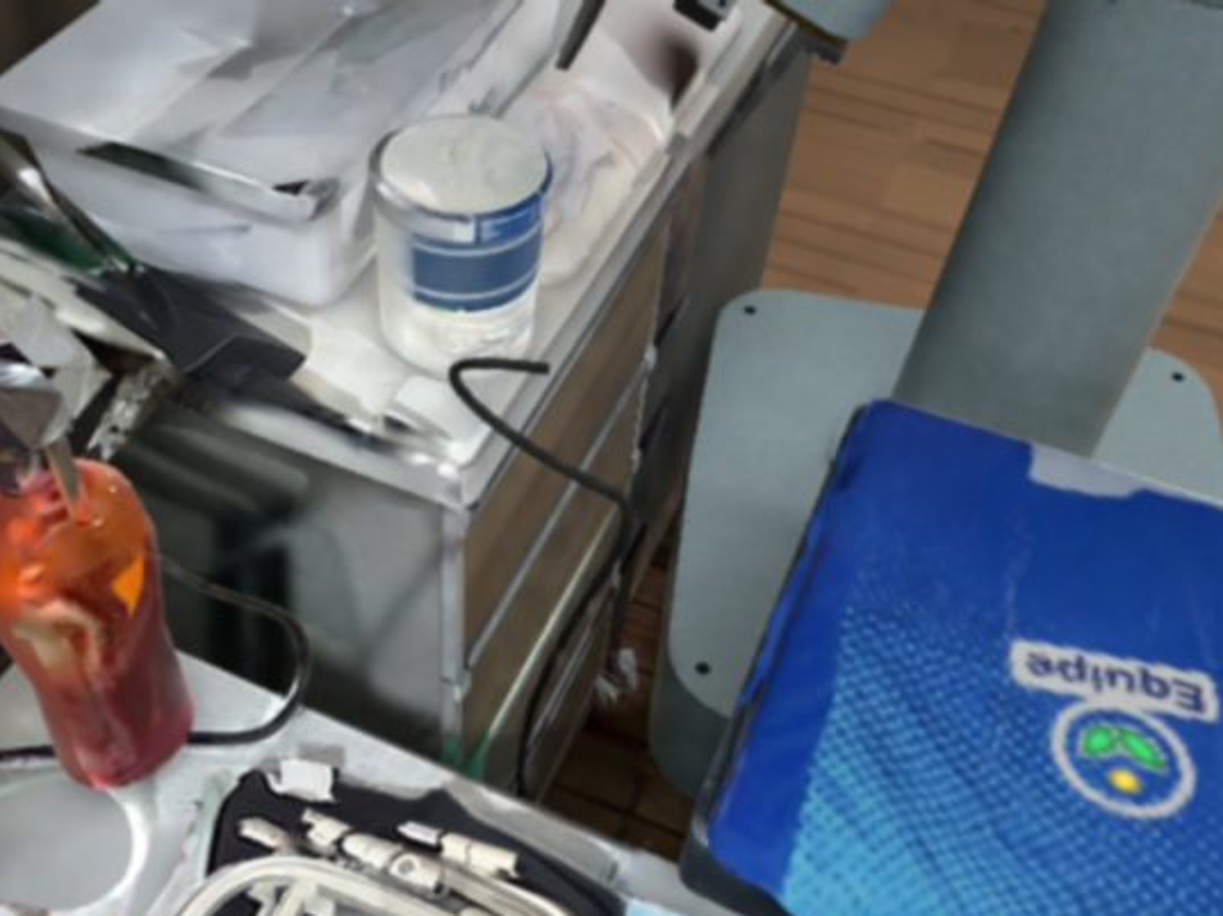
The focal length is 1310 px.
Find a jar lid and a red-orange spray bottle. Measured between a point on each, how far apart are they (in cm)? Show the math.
Jar lid: pixel (506, 187), depth ≈ 65.1 cm
Red-orange spray bottle: pixel (133, 700), depth ≈ 60.0 cm
Gap in the image plane ≈ 30.2 cm
Depth gap = 65.1 - 60.0 = 5.1 cm
Total distance = √(gap in the image plane² + depth gap²) = √(30.2² + 5.1²) = 30.6 cm
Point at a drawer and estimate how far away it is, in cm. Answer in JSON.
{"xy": [456, 705], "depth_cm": 89.7}
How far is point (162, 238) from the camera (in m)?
0.78
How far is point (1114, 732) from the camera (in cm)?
57.5
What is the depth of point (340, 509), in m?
0.78
